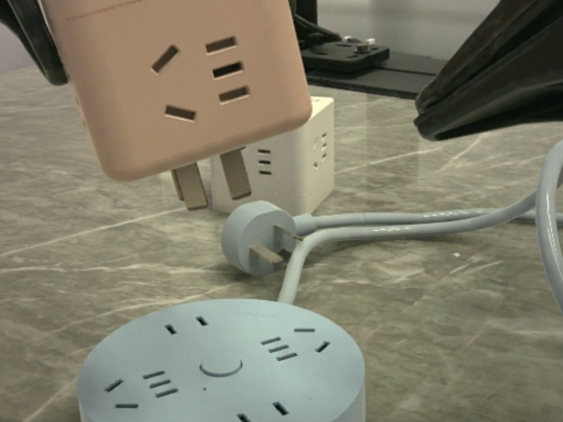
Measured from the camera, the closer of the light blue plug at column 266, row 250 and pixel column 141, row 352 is pixel column 141, row 352.
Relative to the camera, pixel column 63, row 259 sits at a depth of 46.4 cm.
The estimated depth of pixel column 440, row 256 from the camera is 45.2 cm.
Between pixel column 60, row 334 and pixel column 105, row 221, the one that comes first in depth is pixel column 60, row 334.
